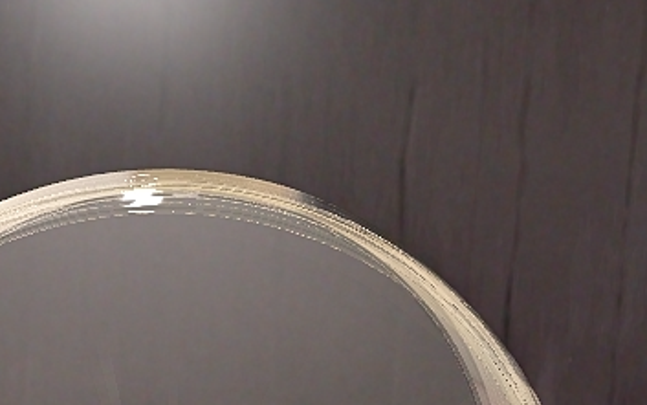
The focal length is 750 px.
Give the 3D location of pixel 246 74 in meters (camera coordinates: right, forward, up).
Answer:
(-0.010, 0.096, 0.016)

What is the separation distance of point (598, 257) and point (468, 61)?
0.107ft

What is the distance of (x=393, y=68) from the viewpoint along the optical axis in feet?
0.324

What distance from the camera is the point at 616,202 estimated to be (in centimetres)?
10.5

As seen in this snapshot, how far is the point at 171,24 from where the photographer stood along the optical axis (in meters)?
0.094

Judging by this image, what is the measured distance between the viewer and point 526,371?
10.5 cm

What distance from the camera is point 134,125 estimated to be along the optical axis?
9.4cm

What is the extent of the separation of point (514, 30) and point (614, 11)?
1.4 centimetres

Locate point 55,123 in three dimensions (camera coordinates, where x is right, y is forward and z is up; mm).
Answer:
(-33, 92, 10)

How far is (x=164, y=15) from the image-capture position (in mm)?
94

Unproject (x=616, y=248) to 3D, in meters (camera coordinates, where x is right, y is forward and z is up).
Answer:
(0.041, 0.106, -0.006)

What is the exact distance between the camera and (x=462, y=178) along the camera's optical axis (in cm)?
10.1

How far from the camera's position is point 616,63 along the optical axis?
0.340 feet

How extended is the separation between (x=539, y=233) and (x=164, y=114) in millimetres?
53

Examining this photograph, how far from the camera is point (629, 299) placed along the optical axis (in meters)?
0.106

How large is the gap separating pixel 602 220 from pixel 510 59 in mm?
26
